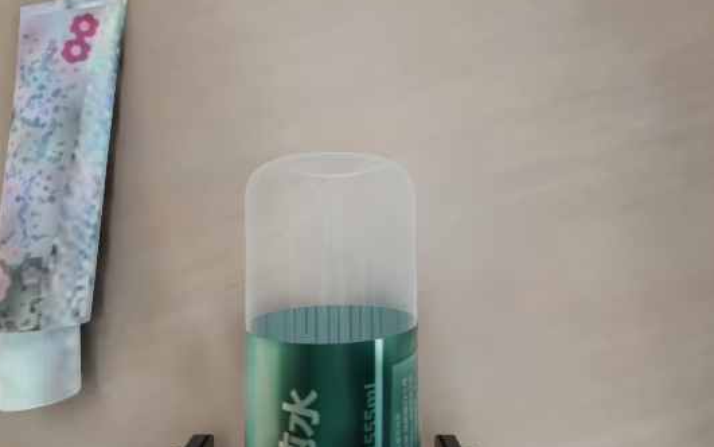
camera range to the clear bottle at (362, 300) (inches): 4.6
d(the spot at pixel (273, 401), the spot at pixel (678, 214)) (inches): 7.9
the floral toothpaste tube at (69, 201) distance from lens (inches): 6.0
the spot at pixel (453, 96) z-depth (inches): 7.3
